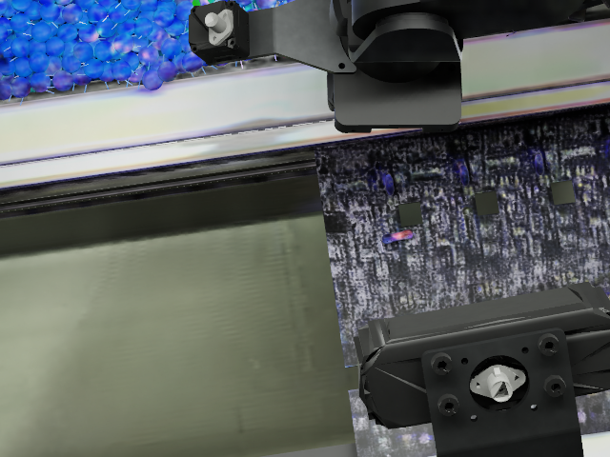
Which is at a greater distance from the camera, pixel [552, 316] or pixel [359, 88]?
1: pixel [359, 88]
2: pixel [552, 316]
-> 1: pixel [359, 88]
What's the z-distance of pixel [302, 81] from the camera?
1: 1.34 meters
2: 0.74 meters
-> 1: 1.34 meters
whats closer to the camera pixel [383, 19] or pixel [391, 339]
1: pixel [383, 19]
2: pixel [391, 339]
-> 2: pixel [391, 339]
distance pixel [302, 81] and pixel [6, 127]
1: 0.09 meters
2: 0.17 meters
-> 2: 0.17 meters
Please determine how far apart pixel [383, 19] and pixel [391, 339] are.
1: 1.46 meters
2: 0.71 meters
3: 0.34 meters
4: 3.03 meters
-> 3: 0.34 meters
